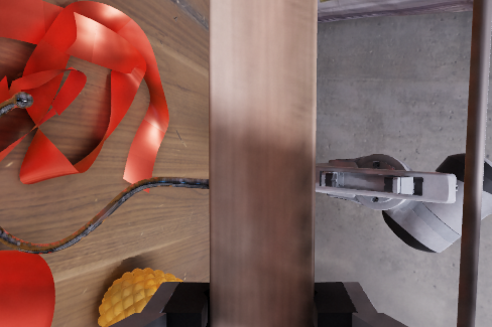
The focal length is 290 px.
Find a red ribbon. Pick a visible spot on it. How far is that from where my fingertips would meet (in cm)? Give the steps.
Where the fingertips would meet: at (261, 302), depth: about 8.7 cm
Red ribbon: at (131, 58), depth: about 31.9 cm
Ahead = object depth - fingertip depth = 31.9 - 8.7 = 23.2 cm
Right of the fingertips: about -15.2 cm
Down from the fingertips: about -14.6 cm
Distance = sqrt(ahead^2 + right^2 + down^2) = sqrt(23.2^2 + (-15.2)^2 + (-14.6)^2) = 31.3 cm
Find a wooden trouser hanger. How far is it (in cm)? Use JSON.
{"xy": [280, 186], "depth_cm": 7.3}
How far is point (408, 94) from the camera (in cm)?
91.4
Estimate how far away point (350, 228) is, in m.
0.926
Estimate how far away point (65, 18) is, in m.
0.255
